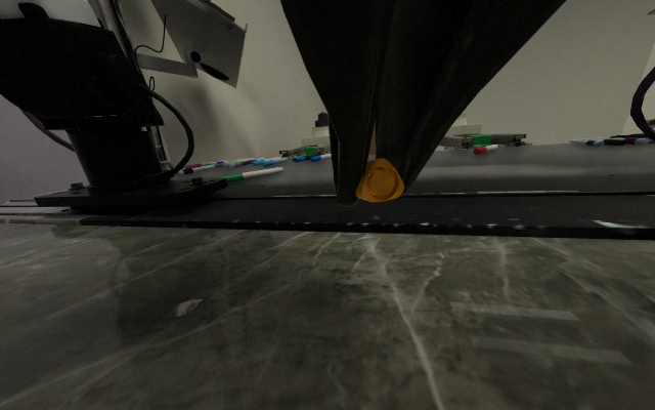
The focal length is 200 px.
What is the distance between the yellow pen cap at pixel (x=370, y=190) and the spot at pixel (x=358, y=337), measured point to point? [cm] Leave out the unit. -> 4.8
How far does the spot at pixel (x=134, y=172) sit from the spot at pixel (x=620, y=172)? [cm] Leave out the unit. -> 50.1
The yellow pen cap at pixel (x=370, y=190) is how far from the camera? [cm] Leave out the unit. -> 5.7
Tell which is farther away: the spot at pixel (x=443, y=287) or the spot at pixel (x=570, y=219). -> spot at pixel (x=570, y=219)
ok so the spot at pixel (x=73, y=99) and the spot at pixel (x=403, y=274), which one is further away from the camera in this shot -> spot at pixel (x=73, y=99)
